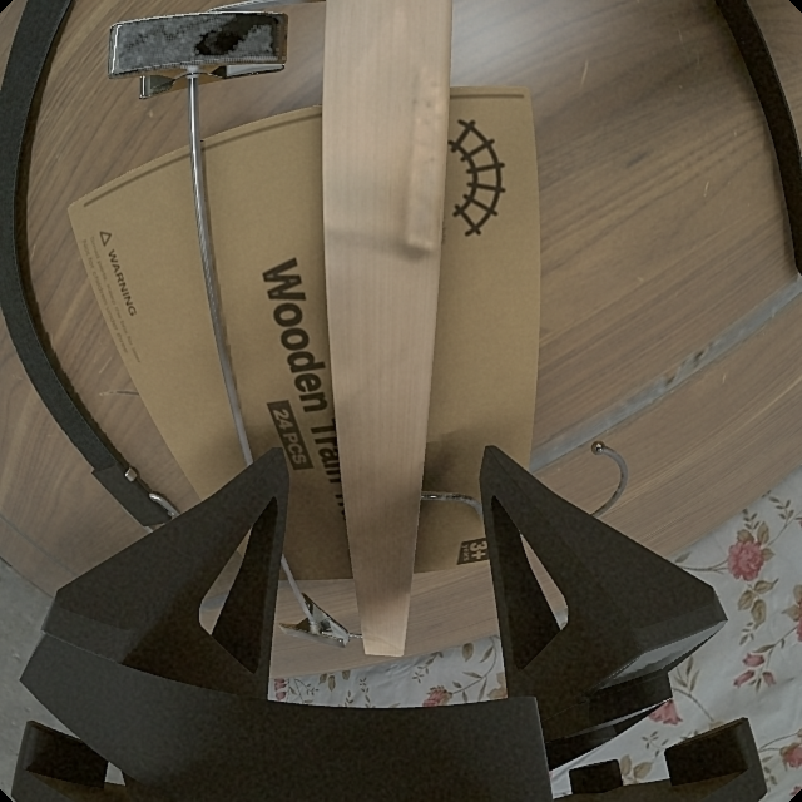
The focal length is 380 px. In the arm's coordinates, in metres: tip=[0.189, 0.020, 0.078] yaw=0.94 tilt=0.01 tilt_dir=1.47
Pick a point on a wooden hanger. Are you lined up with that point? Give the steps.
Wooden hanger: at (372, 188)
Spot straight below the gripper: (383, 444)
Error right in the image ≈ -0.002 m
Error up in the image ≈ 0.074 m
Image right, in the arm's axes = (cos(yaw), sin(yaw)) = (cos(0.94), sin(0.94)) = (0.590, 0.808)
Image up, in the arm's axes = (-sin(yaw), cos(yaw)) = (-0.808, 0.590)
Move = error right * image right + error up * image up = -0.002 * (0.590, 0.808) + 0.074 * (-0.808, 0.590) = (-0.061, 0.042) m
New position = tip + move = (0.189, 0.020) + (-0.061, 0.042) = (0.128, 0.062) m
Length of the move = sqrt((-0.061)^2 + 0.042^2) = 0.074 m
Lined up (within 0.02 m)? 0.074 >= 0.02, so no
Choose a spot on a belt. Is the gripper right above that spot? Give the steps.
Belt: at (115, 480)
Spot straight below the gripper: (383, 444)
Error right in the image ≈ -0.195 m
Error up in the image ≈ -0.094 m
Image right, in the arm's axes = (cos(yaw), sin(yaw)) = (cos(0.94), sin(0.94)) = (0.590, 0.808)
Image up, in the arm's axes = (-sin(yaw), cos(yaw)) = (-0.808, 0.590)
Move = error right * image right + error up * image up = -0.195 * (0.590, 0.808) + (-0.094) * (-0.808, 0.590) = (-0.039, -0.213) m
New position = tip + move = (0.189, 0.020) + (-0.039, -0.213) = (0.150, -0.193) m
Length of the move = sqrt((-0.039)^2 + (-0.213)^2) = 0.217 m
Lined up (within 0.02 m)? 0.217 >= 0.02, so no
